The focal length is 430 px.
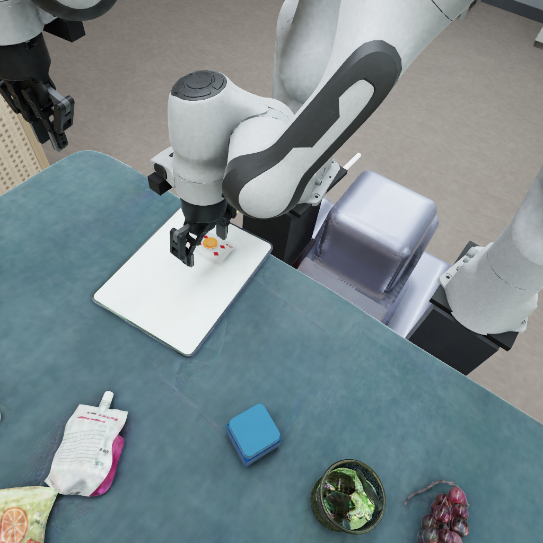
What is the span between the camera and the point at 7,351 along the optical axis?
2.391 ft

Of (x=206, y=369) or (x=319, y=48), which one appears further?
(x=206, y=369)

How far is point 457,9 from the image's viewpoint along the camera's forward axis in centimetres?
42.2

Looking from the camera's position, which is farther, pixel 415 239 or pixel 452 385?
pixel 415 239

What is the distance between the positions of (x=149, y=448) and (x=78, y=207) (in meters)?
0.543

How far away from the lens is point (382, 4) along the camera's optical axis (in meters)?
0.413

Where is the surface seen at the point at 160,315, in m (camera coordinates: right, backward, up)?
(-0.206, -0.790, -0.081)

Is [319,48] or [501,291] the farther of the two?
[501,291]

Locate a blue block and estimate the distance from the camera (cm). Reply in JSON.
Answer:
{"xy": [260, 427], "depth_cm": 63.9}

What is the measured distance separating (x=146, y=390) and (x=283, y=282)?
1.077ft

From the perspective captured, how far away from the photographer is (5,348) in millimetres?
732

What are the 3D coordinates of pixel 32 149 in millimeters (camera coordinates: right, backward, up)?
(-756, -1348, 387)

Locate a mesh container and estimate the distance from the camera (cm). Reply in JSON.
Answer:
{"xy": [314, 508], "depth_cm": 63.4}

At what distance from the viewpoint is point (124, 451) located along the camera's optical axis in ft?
2.155

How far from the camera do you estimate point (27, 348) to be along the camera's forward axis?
735 mm

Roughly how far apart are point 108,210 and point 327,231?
1.610 ft

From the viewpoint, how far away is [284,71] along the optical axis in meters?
0.680

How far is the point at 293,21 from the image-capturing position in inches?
26.23

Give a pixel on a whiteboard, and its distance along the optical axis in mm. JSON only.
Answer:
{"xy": [190, 300], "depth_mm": 814}

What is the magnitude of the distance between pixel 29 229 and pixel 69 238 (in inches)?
3.36
